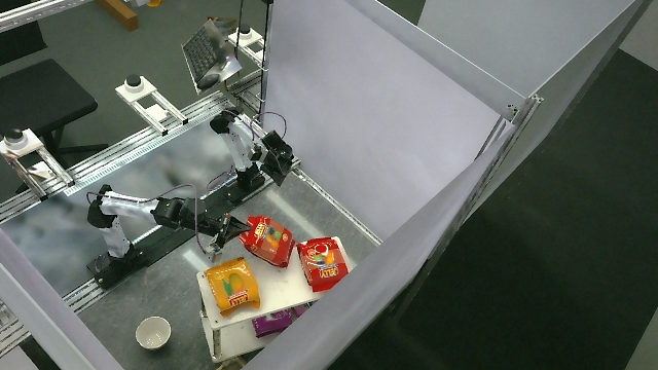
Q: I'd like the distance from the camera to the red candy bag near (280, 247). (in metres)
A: 1.72
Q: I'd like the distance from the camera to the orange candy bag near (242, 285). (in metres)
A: 1.63
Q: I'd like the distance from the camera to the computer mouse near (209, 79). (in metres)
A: 2.20
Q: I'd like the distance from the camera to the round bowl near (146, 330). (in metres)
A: 1.88
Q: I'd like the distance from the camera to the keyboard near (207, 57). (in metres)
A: 2.28
